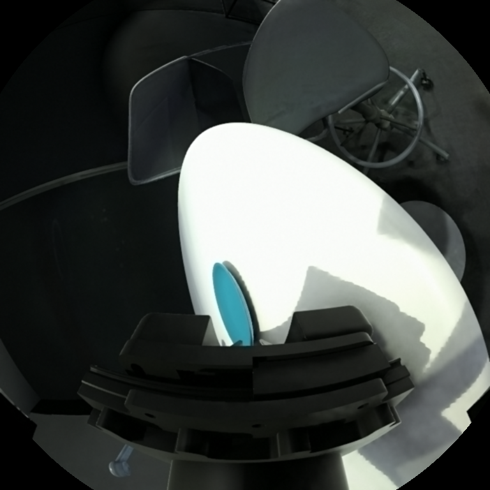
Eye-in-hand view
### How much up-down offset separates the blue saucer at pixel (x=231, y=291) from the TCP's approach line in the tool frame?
1.5 cm up

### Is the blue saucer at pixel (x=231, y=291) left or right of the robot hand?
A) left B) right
A

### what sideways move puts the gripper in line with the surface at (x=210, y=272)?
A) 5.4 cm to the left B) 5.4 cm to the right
A

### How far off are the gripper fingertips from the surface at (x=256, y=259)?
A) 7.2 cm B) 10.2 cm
A

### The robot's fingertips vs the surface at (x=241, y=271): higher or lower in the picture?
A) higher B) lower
B

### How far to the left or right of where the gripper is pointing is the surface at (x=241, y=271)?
0.7 cm to the left

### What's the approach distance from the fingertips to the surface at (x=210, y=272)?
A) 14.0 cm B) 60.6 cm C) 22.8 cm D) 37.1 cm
A

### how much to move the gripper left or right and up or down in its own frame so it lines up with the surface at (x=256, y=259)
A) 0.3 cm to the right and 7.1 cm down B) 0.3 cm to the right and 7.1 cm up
B

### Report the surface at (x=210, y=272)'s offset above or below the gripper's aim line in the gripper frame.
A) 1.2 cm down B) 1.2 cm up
A

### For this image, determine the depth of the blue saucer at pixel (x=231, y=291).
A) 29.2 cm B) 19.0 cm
B

